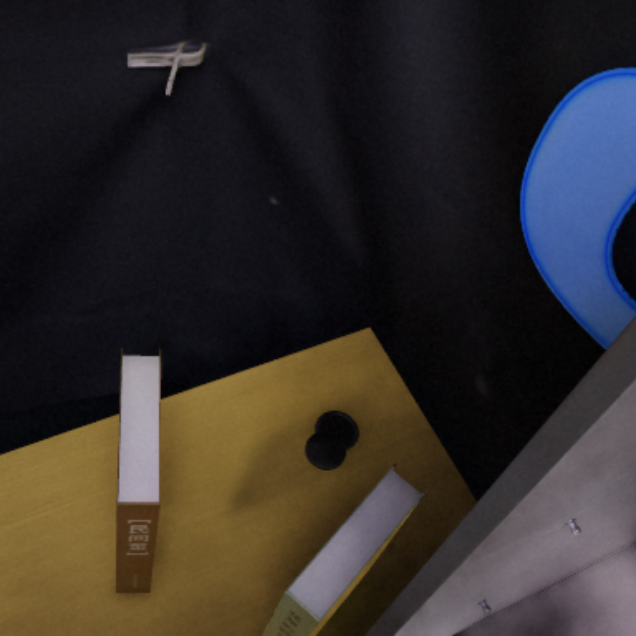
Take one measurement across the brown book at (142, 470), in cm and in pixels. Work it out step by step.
Actual span ~ 4.0 cm
Endpoints: (118, 470), (160, 470)
Span in pixels = 160 - 118 = 42 px
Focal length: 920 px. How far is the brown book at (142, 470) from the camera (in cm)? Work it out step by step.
Depth = focal length * actual span / span in pixels = 920 * 4.0 / 42 = 87.6 cm
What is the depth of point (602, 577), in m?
0.821
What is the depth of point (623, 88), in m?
0.808
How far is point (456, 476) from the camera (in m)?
1.232
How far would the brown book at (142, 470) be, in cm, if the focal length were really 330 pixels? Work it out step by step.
Depth = focal length * actual span / span in pixels = 330 * 4.0 / 42 = 31.4 cm
